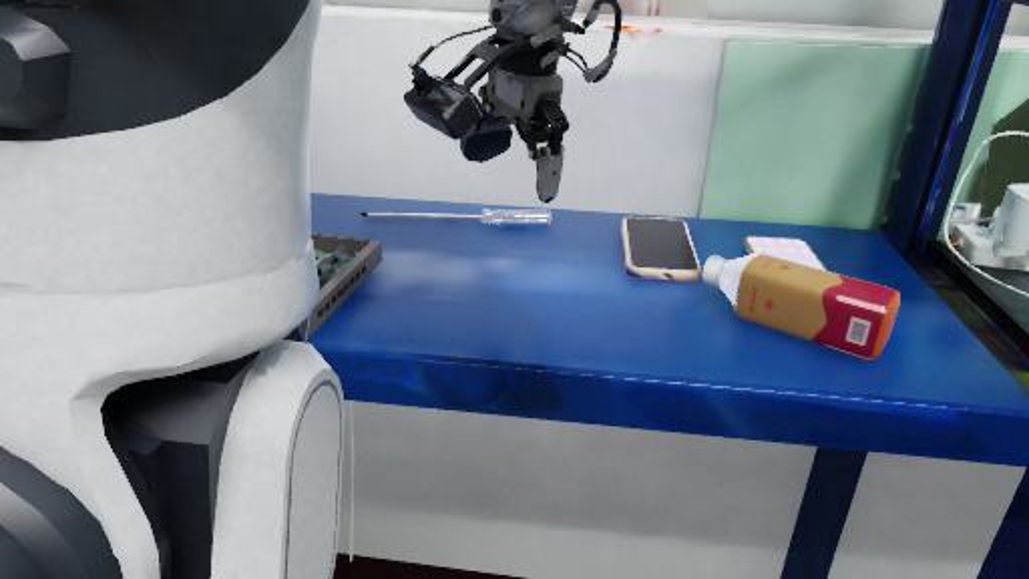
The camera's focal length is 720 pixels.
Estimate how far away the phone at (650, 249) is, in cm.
86.2
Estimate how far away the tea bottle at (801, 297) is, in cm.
64.9
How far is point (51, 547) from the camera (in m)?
0.294
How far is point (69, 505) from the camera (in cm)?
30.5
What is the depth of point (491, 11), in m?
0.634
